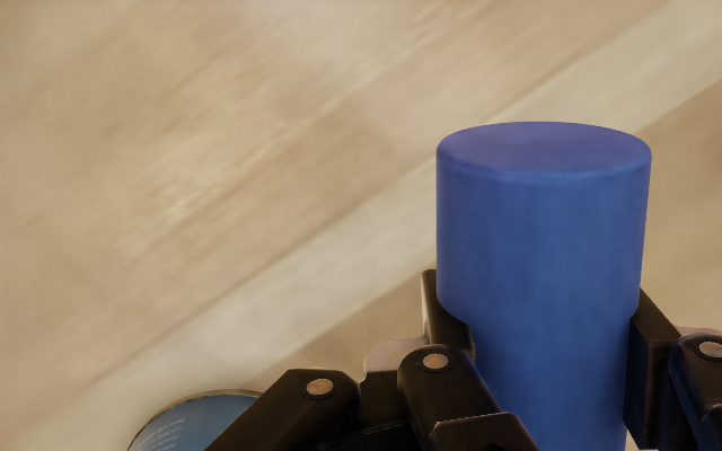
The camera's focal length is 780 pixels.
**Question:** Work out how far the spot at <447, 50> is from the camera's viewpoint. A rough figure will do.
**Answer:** Roughly 8 in.

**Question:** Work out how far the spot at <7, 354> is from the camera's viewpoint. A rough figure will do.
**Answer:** Roughly 9 in.

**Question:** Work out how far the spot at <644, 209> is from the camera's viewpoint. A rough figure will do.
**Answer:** Roughly 5 in.

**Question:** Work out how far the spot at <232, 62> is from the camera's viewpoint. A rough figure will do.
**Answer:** Roughly 8 in.

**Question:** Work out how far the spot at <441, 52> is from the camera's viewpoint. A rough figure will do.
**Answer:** Roughly 8 in.

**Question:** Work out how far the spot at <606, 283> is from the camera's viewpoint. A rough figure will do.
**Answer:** Roughly 5 in.

